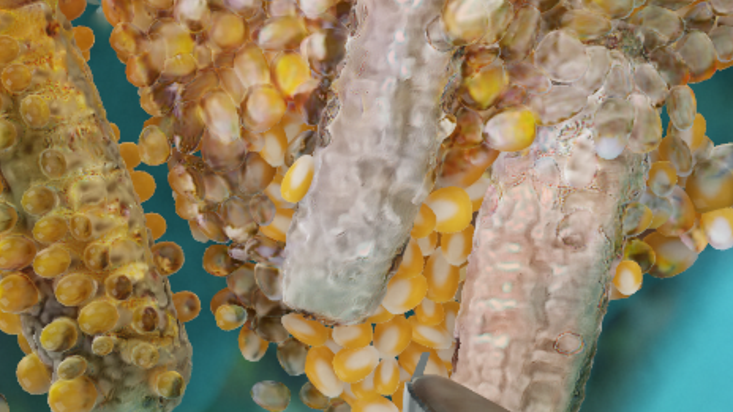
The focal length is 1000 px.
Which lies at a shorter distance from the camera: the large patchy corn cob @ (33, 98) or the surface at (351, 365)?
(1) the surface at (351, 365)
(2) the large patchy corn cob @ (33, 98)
(2) the large patchy corn cob @ (33, 98)

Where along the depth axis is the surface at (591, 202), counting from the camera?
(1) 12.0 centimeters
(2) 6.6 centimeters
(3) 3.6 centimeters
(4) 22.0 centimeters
(4) 22.0 centimeters

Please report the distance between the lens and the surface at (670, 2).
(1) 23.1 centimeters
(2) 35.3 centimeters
(1) 23.1 centimeters

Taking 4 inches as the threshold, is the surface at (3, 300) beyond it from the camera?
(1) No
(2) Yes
(2) Yes

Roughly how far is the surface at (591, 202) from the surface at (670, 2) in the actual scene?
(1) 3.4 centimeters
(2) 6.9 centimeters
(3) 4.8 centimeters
(3) 4.8 centimeters

